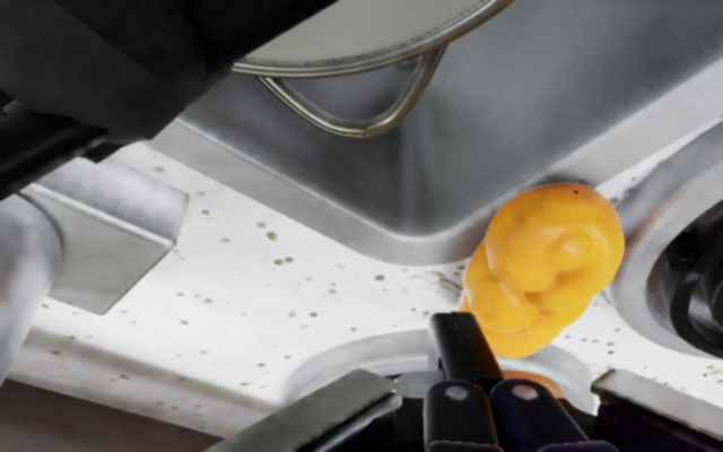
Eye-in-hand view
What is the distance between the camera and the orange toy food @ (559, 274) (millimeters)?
Estimated at 175 mm.

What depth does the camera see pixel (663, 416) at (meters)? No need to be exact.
About 0.11 m from the camera.

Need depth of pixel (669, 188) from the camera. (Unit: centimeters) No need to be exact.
Roughly 17 cm.

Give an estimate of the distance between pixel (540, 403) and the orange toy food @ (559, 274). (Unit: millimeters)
Straight line: 63 mm.

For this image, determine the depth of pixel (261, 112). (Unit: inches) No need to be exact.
I'd say 7 in.

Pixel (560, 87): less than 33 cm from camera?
Yes.

